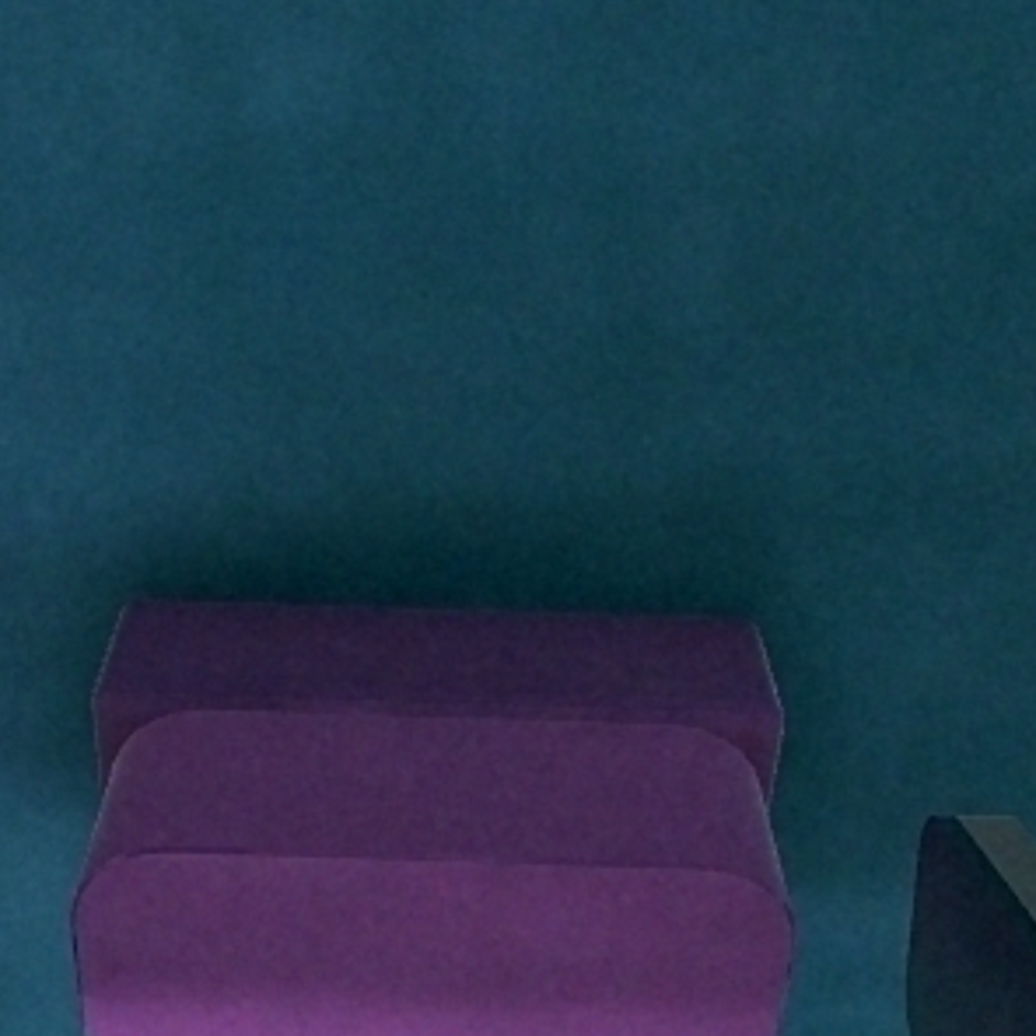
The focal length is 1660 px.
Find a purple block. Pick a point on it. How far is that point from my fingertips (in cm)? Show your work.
Where the fingertips would meet: pixel (431, 883), depth: about 15.3 cm
Purple block: pixel (404, 897), depth: about 13.9 cm
Forward = object depth - fingertip depth = 13.9 - 15.3 = -1.4 cm
Right of the fingertips: about -0.2 cm
Down from the fingertips: about 0.0 cm
Total distance = sqrt(forward^2 + right^2 + down^2) = sqrt((-1.4)^2 + (-0.2)^2 + 0.0^2) = 1.4 cm
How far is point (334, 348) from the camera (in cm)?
15.4
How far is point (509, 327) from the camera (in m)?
0.152
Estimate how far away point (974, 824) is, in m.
0.138
